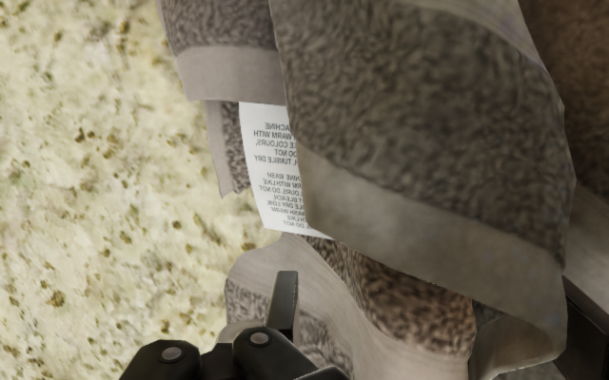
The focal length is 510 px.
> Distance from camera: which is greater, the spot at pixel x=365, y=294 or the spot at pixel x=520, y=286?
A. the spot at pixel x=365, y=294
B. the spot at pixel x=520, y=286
A.
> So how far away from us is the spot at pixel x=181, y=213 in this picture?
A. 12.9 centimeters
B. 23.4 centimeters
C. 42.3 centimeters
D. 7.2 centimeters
B.
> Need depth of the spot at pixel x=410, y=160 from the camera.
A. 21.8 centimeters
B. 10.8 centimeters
B.
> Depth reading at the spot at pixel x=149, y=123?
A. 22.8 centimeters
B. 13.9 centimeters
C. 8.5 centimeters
A.
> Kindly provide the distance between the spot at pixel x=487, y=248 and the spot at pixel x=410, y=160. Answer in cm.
2.7 centimeters
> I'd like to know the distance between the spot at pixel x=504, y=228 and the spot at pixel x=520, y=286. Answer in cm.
1.3 centimeters
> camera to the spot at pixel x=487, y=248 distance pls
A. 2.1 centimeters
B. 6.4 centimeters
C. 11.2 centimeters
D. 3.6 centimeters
C.
